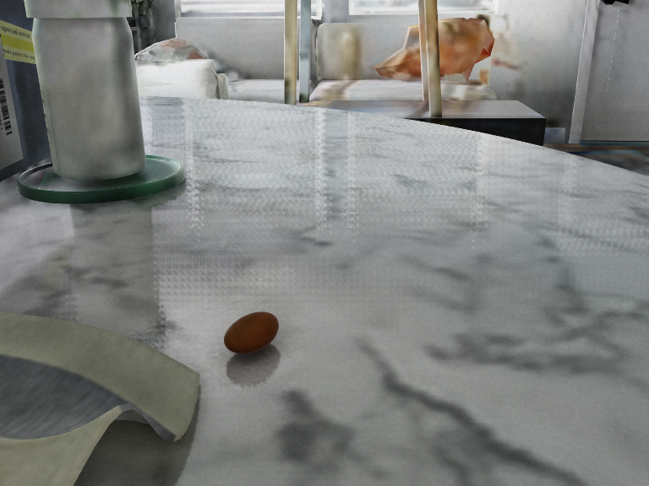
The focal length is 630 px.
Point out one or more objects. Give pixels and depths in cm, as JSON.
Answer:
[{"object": "white bottle", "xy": [84, 112], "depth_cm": 31.2}]

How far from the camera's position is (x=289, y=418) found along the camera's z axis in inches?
5.88

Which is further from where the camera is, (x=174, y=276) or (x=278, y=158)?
(x=278, y=158)

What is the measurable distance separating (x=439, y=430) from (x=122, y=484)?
0.228 ft

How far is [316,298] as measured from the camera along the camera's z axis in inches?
8.27

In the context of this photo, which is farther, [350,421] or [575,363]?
[575,363]

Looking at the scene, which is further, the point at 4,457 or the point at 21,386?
the point at 21,386

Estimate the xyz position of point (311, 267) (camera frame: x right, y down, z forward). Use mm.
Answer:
(-5, 9, 235)

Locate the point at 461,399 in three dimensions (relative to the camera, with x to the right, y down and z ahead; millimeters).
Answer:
(34, 39, 156)

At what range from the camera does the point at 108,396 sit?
0.14 metres

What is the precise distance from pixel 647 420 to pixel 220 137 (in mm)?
372

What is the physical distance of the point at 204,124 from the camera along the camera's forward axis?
51.8 centimetres

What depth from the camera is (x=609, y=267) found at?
233 mm

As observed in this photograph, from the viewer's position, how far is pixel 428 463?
0.13 meters

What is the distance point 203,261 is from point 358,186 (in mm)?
123

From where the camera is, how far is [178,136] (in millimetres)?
472

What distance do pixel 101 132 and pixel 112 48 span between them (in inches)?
1.62

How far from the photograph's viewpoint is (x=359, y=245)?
0.841 ft
